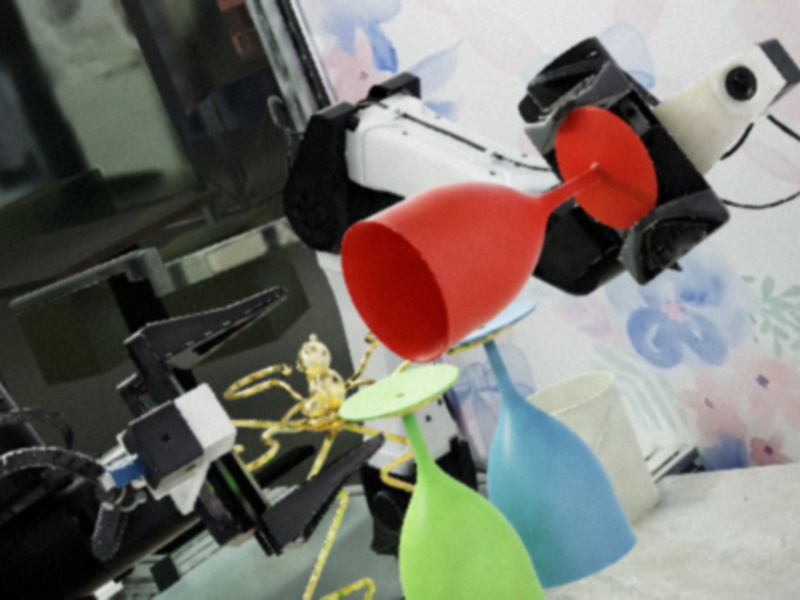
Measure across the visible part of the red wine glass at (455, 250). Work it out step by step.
True span ~ 18.3 cm
Endpoints: (360, 315), (633, 131)
Span in the image = sqrt((633 - 360)**2 + (315 - 131)**2) = 329 px
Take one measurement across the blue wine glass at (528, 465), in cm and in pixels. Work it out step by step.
True span ~ 6.7 cm
Endpoints: (488, 490), (578, 435)
Span in the image = sqrt((578 - 488)**2 + (490 - 435)**2) = 105 px
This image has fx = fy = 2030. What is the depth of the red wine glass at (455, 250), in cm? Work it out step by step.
Depth = focal length * true span / span in the image = 2030 * 18.3 / 329 = 112.9 cm
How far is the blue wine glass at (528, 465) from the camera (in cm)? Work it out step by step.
Depth = focal length * true span / span in the image = 2030 * 6.7 / 105 = 129.5 cm
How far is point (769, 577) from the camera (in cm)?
152.1
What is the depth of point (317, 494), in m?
1.057
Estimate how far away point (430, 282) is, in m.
1.121
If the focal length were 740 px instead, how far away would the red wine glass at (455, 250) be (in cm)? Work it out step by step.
Depth = focal length * true span / span in the image = 740 * 18.3 / 329 = 41.2 cm
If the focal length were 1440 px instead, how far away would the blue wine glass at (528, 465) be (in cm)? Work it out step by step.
Depth = focal length * true span / span in the image = 1440 * 6.7 / 105 = 91.9 cm
